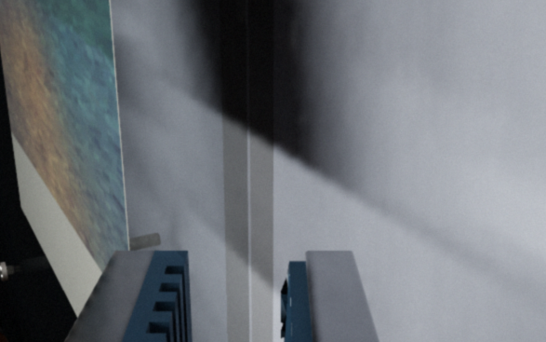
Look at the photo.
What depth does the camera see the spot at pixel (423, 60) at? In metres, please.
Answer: 0.121 meters
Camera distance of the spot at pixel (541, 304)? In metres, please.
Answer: 0.113 meters
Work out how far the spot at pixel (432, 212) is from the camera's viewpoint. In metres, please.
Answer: 0.133 meters
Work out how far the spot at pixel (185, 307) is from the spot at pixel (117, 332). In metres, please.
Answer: 0.015 meters
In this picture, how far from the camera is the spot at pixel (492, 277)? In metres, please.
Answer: 0.122 meters
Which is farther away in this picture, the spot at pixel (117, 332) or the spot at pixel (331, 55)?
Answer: the spot at pixel (331, 55)
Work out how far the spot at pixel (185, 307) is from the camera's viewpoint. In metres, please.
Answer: 0.084 meters
